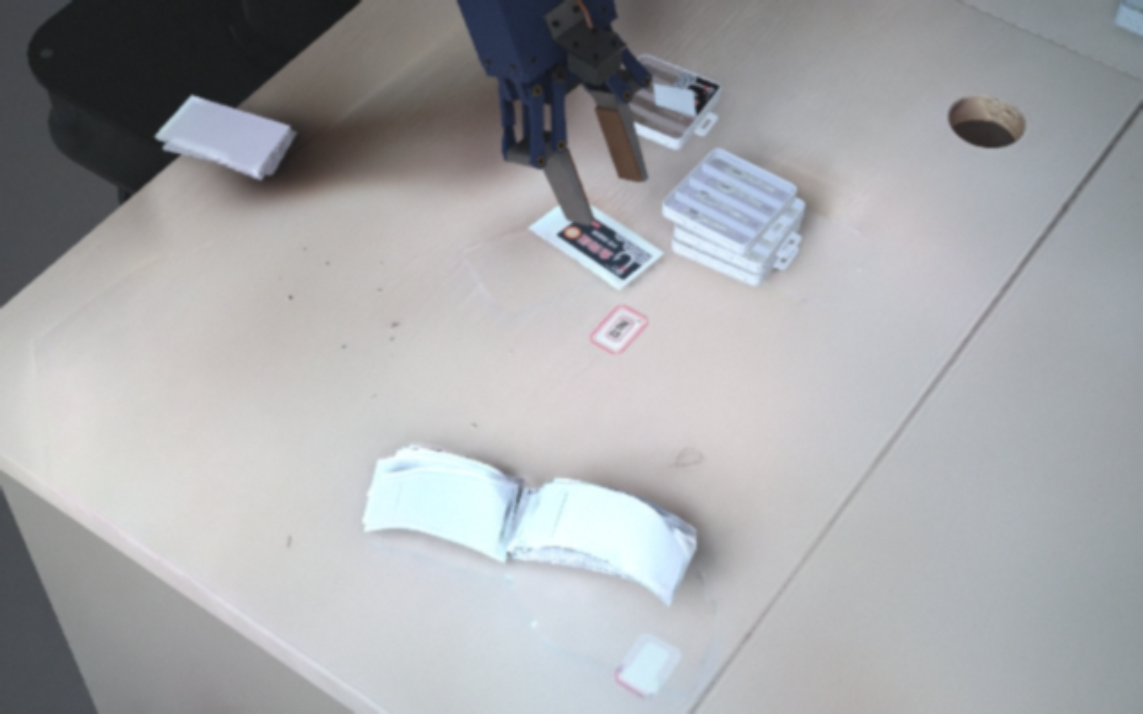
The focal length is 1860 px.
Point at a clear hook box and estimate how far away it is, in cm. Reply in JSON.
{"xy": [750, 200], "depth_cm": 121.7}
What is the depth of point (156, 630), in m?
1.250
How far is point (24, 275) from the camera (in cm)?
219.9
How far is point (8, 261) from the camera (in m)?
2.213
